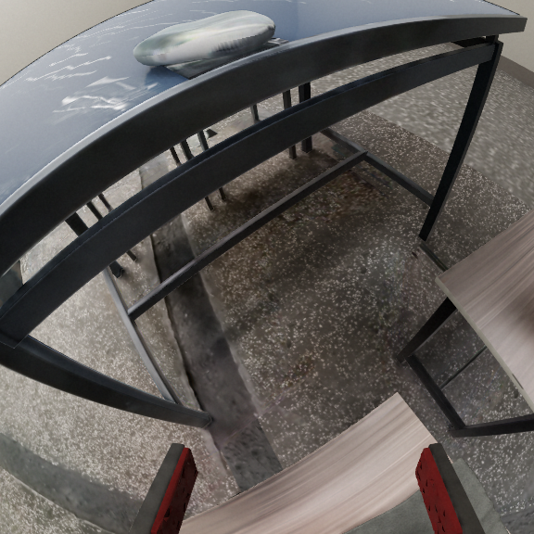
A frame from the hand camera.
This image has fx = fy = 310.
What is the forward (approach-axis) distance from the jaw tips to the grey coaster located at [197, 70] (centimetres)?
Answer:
Around 12.6 centimetres to go.
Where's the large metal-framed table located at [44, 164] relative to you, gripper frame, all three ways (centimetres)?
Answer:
The move is 16.6 centimetres to the left, 12.5 centimetres up and 7.7 centimetres forward.
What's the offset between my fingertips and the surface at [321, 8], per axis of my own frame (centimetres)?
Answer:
It needs 1.7 centimetres to the right, 30.8 centimetres up and 25.5 centimetres forward.
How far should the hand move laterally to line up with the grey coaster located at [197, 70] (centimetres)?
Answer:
7.4 centimetres to the left, approximately.
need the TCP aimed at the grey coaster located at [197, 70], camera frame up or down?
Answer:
Up, toward the grey coaster located at [197, 70].
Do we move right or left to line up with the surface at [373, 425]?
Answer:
Right for the surface at [373, 425].
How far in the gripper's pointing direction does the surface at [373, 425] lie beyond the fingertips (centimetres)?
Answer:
19.9 centimetres or so.
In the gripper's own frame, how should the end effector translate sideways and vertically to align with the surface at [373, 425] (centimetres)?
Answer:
To center the surface at [373, 425] on the tool axis, the gripper moves 8.1 centimetres to the right and 17.5 centimetres down.
